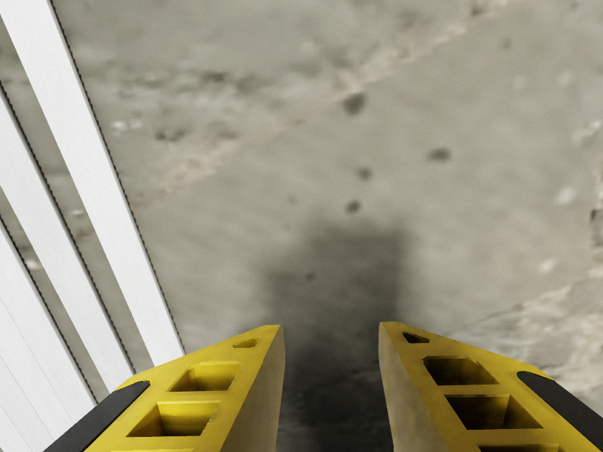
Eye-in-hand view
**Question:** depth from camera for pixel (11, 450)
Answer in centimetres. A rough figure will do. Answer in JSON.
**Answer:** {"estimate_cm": 18}

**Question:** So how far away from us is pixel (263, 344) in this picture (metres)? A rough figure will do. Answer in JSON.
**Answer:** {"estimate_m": 0.08}

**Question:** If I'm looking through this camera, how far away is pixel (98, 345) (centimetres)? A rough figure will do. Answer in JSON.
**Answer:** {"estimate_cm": 15}

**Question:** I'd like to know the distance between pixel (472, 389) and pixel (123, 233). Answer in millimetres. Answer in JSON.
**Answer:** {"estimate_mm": 116}

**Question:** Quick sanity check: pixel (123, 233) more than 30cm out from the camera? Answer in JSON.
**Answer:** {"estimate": false}

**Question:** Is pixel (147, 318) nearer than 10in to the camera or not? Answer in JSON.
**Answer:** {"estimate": true}

